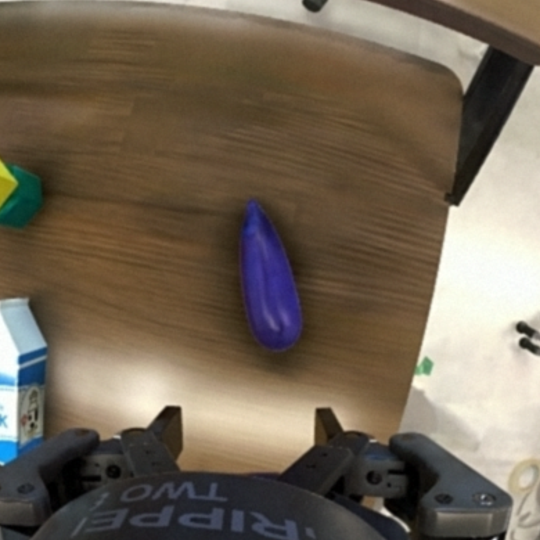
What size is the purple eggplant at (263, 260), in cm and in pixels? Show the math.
Actual size ≈ 9.0 cm
Edges: (251, 199), (281, 350)
Size in pixels = √((281 - 251)² + (350 - 199)²) = 154 px
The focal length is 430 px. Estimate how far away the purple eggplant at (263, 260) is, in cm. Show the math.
Depth = focal length × actual size / size in pixels = 430 × 9.0 / 154 = 25.1 cm
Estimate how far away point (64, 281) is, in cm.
26.4
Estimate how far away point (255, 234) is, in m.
0.242
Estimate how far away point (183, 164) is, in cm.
26.2
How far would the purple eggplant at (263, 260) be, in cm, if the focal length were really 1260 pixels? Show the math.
Depth = focal length × actual size / size in pixels = 1260 × 9.0 / 154 = 73.6 cm
